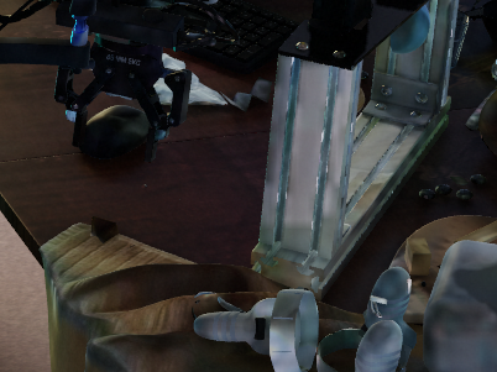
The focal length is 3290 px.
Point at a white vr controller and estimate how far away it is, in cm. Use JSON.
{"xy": [278, 320], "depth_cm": 323.7}
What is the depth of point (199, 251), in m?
3.528
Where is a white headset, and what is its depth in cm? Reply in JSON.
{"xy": [479, 272], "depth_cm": 332.4}
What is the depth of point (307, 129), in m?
3.390
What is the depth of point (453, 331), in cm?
326.5
